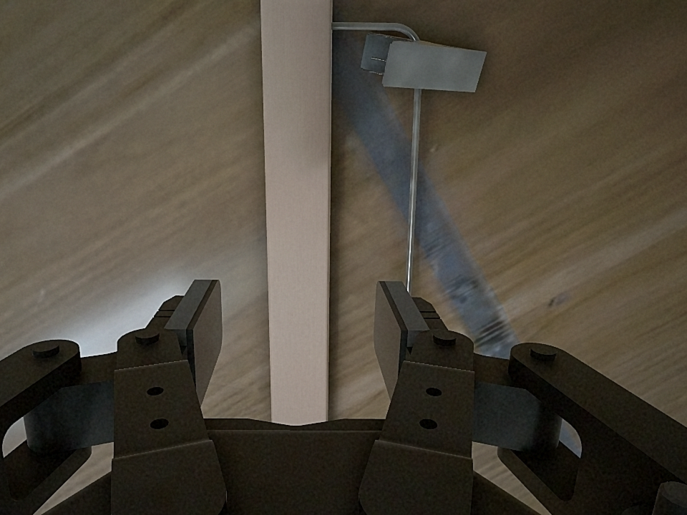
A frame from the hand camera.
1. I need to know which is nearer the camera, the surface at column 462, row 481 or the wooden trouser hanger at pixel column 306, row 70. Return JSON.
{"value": "surface at column 462, row 481"}
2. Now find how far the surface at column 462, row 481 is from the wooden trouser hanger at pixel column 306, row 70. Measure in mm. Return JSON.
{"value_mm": 181}
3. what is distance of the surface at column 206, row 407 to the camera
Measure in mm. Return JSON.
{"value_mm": 269}
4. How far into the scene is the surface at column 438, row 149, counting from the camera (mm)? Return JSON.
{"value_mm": 242}
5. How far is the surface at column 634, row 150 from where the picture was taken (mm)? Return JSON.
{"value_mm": 251}
